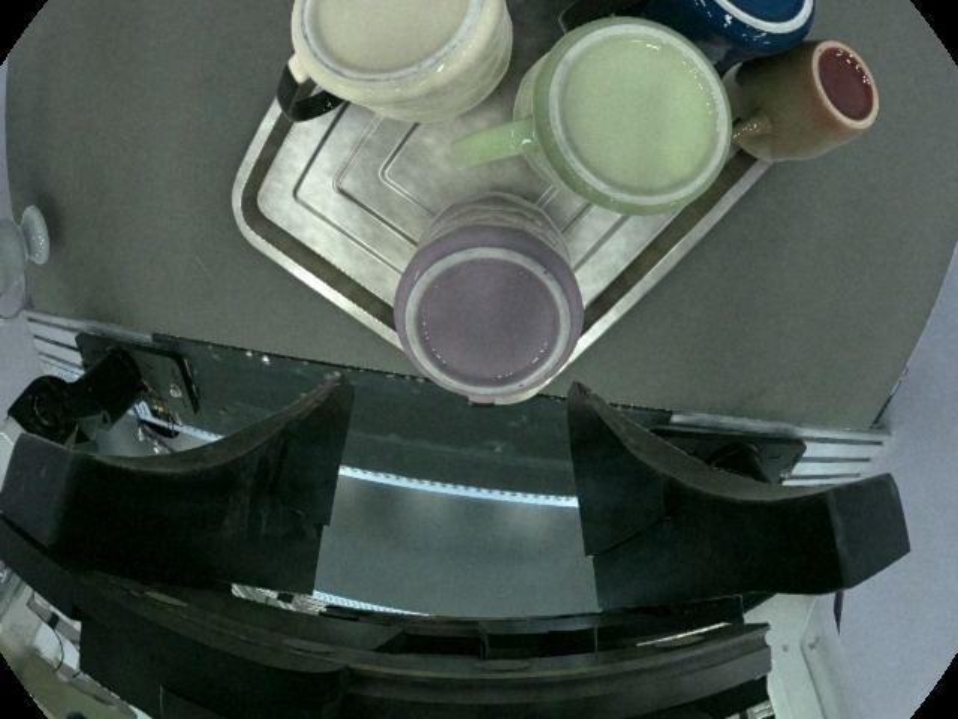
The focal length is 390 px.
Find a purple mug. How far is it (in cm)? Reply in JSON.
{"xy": [515, 280], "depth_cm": 15.1}
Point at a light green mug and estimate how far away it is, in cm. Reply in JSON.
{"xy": [589, 104], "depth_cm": 11.2}
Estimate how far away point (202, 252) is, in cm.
23.8
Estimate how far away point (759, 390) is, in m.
0.275
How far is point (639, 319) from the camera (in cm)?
25.0
